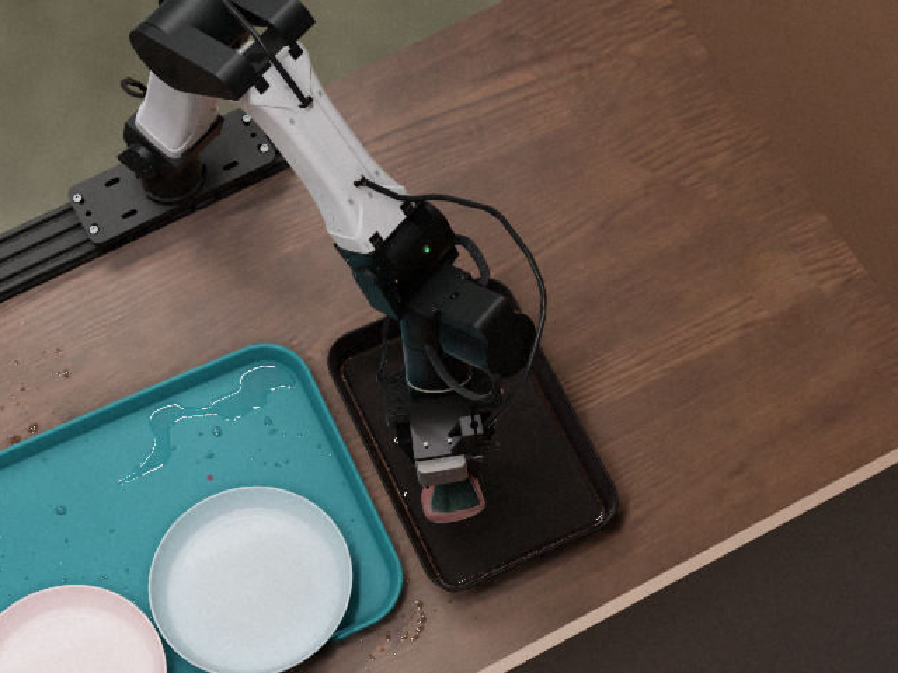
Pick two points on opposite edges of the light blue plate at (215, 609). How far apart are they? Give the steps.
Actual size ≈ 18.4 cm
Edge pixels: (148, 579), (352, 579)
Apparent size = 352 - 148 = 204 px
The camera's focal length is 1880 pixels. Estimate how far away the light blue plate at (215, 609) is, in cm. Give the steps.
Depth = focal length * actual size / apparent size = 1880 * 18.4 / 204 = 169.6 cm
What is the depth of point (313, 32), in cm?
281.4
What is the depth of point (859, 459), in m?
1.743
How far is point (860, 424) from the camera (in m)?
1.757
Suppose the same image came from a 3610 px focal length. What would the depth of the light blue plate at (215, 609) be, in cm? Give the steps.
Depth = focal length * actual size / apparent size = 3610 * 18.4 / 204 = 325.6 cm
